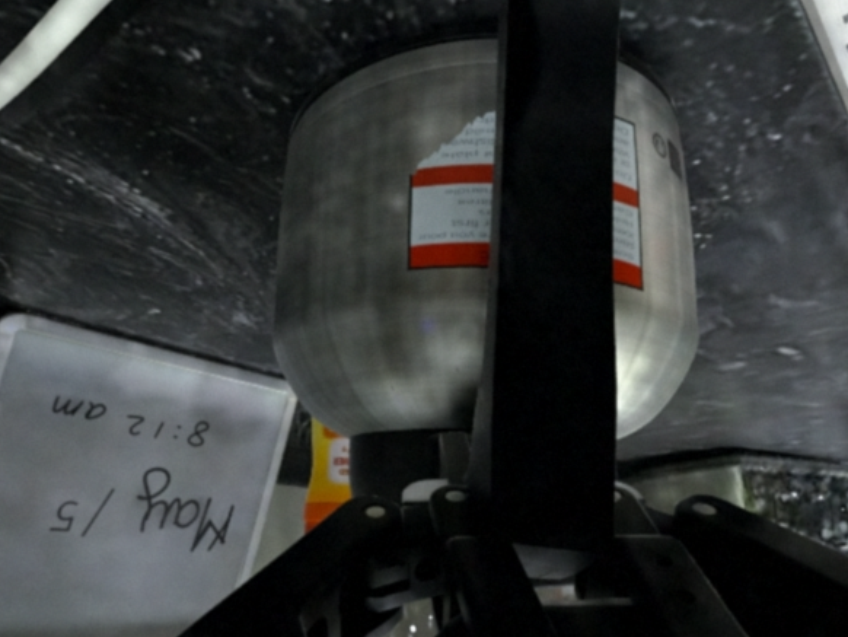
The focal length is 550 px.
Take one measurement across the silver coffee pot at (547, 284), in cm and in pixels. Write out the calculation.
Physical size ≈ 13.7 cm
Opposite edges: (277, 274), (694, 274)
Size in pixels = 694 - 277 = 417 px
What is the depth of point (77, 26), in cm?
16.2
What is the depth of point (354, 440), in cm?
20.4
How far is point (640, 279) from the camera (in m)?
0.160
